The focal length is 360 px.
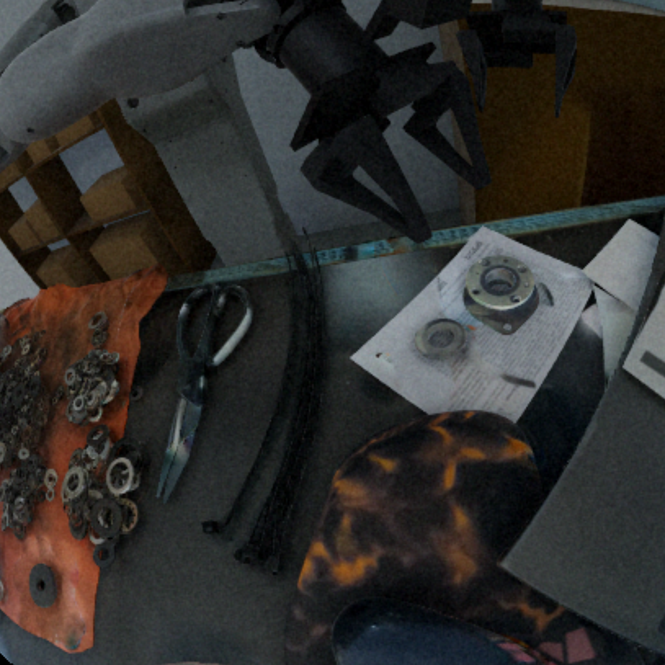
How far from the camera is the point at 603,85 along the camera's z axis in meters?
0.58

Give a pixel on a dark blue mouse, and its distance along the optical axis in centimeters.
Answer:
(396, 646), 10.6 centimeters

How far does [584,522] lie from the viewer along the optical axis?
0.11 metres

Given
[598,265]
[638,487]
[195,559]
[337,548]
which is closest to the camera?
[638,487]

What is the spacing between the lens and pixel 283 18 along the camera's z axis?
0.523 feet

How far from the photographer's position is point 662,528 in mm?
96

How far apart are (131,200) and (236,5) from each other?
187.8cm

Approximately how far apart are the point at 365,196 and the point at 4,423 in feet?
1.35

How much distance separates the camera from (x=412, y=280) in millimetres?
261

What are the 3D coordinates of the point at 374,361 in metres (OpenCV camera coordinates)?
(0.026, 0.019, 0.226)

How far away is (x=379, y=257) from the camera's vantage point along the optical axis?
0.936 ft

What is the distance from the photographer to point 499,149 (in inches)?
39.17

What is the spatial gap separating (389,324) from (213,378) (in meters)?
0.13

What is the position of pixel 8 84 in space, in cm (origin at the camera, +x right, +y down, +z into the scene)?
(-32.1, -21.0, 19.0)

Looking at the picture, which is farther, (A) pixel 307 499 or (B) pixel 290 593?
(A) pixel 307 499

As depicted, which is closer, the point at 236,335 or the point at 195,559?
the point at 195,559

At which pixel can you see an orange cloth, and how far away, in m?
[28,319], 0.386 m

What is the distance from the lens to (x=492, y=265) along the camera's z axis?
0.751 ft

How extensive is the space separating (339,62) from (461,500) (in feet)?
0.78
